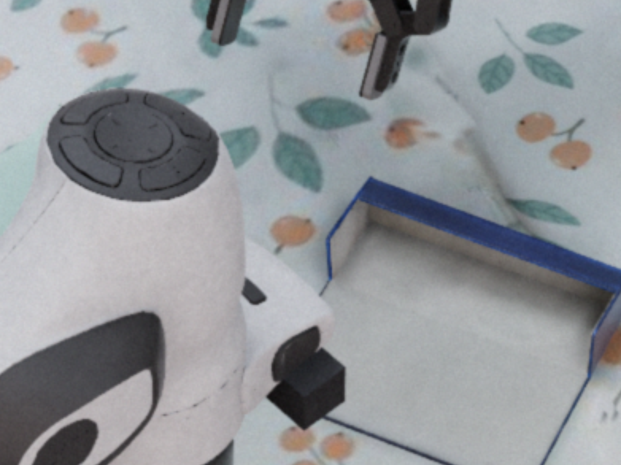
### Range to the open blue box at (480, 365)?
1.77 meters

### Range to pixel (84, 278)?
1.27 meters

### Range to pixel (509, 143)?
1.88 meters

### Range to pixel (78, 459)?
1.30 meters

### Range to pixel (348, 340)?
1.78 meters

